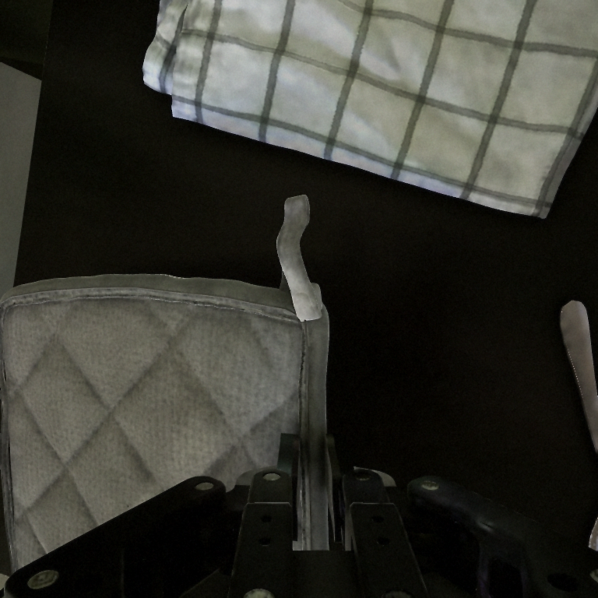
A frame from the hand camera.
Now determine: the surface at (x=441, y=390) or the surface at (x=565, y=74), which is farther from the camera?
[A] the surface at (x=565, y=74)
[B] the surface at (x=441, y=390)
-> [B] the surface at (x=441, y=390)
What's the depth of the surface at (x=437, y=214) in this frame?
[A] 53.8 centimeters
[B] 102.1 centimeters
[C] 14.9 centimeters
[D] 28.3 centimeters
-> [D] 28.3 centimeters
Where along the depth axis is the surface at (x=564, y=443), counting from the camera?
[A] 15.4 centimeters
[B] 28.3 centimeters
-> [B] 28.3 centimeters
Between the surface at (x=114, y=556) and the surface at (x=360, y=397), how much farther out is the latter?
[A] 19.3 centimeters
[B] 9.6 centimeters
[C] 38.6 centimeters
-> [A] 19.3 centimeters
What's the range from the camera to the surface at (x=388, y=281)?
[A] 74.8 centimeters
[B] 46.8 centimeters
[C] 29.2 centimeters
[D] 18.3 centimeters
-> [C] 29.2 centimeters
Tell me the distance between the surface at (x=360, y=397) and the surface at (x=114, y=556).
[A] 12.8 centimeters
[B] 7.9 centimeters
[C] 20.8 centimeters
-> [C] 20.8 centimeters
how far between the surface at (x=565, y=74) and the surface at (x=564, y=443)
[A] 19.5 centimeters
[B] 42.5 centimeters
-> [A] 19.5 centimeters
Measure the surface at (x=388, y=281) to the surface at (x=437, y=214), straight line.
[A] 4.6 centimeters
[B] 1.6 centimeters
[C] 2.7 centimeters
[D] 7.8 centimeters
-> [A] 4.6 centimeters
